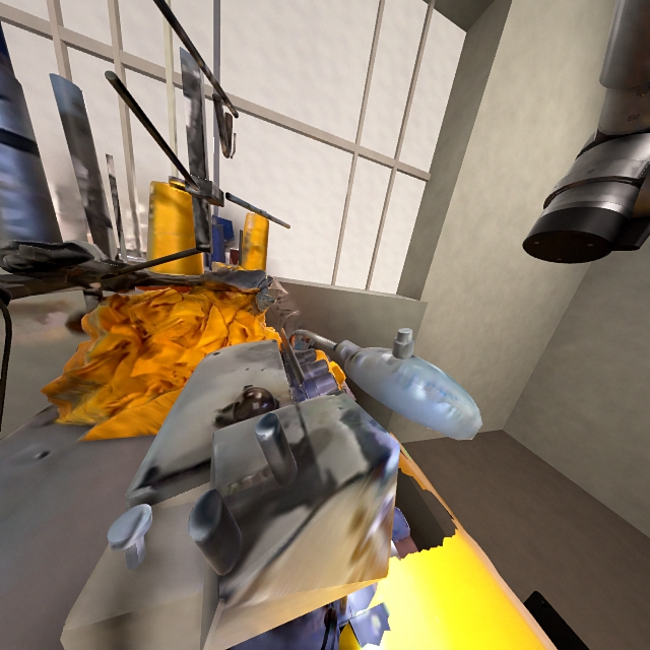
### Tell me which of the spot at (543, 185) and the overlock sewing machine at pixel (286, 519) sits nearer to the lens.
the overlock sewing machine at pixel (286, 519)

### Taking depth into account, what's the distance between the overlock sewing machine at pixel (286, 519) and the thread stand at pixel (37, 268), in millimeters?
360 millimeters

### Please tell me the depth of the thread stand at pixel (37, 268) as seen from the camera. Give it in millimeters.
209 millimeters

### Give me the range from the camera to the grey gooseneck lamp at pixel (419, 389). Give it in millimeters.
86 millimeters

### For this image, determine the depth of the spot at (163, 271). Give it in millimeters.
359 millimeters

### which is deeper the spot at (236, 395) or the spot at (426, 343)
the spot at (426, 343)

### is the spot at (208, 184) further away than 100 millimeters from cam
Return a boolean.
true

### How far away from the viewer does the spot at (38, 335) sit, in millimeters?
598 millimeters

